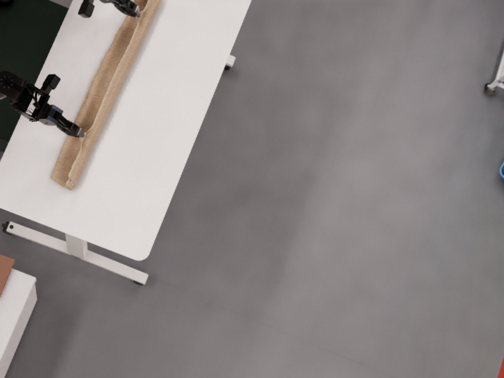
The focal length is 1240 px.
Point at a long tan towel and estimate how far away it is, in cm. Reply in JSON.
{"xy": [97, 94], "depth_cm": 442.3}
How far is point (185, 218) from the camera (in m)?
5.189
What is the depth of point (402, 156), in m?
5.406
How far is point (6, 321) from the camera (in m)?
4.542
